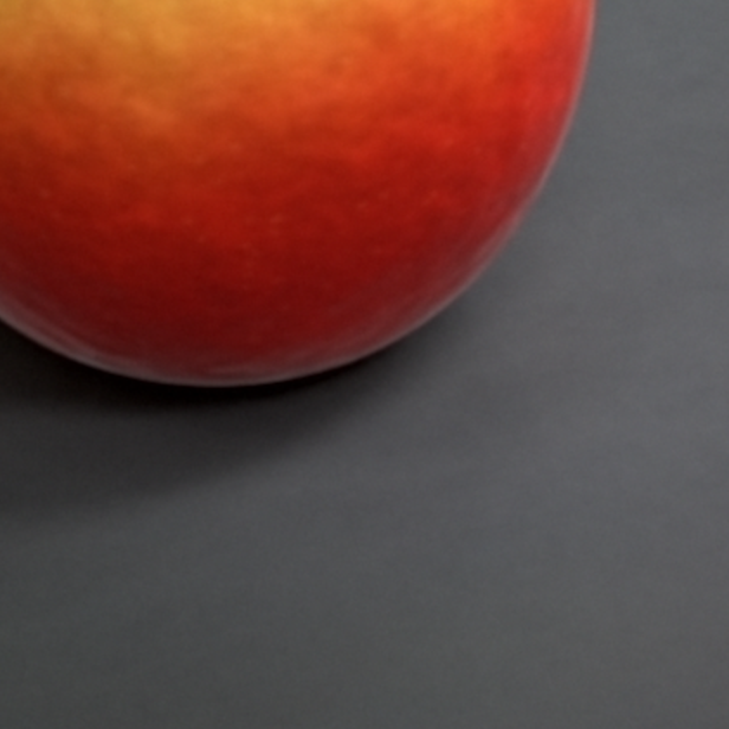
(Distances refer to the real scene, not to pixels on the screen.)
**Question:** The point at [168, 364] from the point at [447, 118], distance?
**Answer:** Close to 3.6 centimetres.

**Question:** What is the distance between the camera and the point at [168, 364]?
**Answer:** About 37.8 centimetres.

**Question:** From this vantage point, how far off is the point at [546, 383]?
**Answer:** Its depth is about 39.0 centimetres.

**Question:** Which has more distance from the camera: the point at [144, 42] or the point at [627, 61]?
**Answer:** The point at [627, 61], I'd say.

